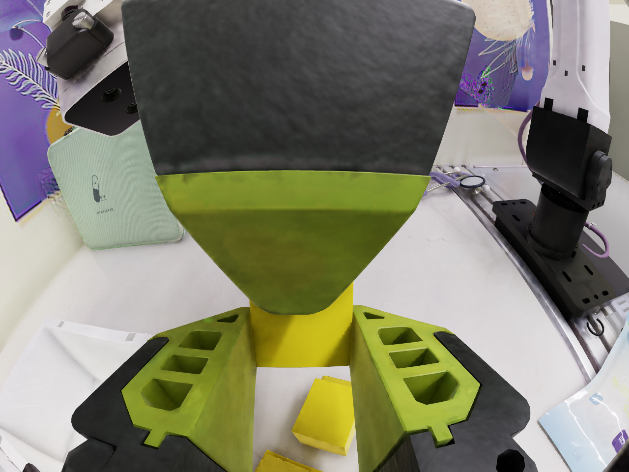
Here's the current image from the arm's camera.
Depth to pixel (457, 222), please.
Answer:
About 33.1 cm
Depth to the yellow toy brick at (334, 404), please.
Answer:
About 13.8 cm
Depth to pixel (484, 313), please.
Answer:
About 20.7 cm
